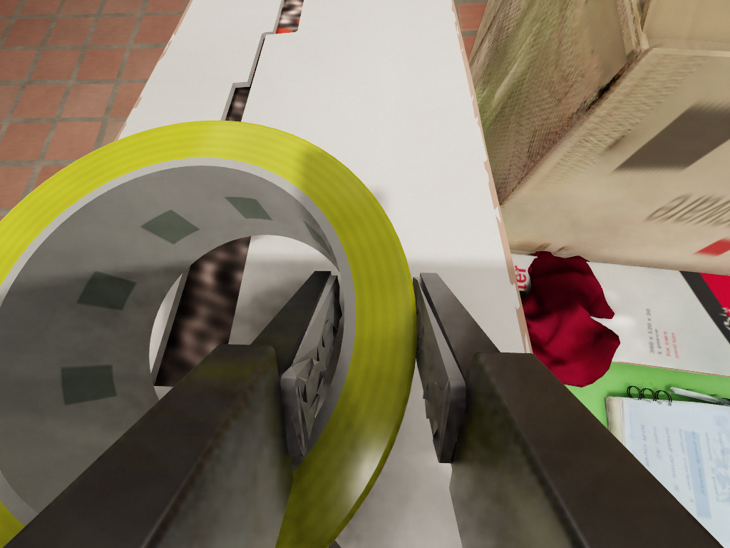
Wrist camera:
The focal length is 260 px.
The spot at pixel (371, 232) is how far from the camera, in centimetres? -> 6.1
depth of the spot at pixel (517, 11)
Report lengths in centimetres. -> 28.8
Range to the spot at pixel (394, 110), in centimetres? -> 17.1
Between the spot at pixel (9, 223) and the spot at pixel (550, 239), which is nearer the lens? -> spot at pixel (9, 223)
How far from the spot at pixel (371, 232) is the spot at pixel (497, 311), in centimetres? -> 8.4
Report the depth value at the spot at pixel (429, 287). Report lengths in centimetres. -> 6.0
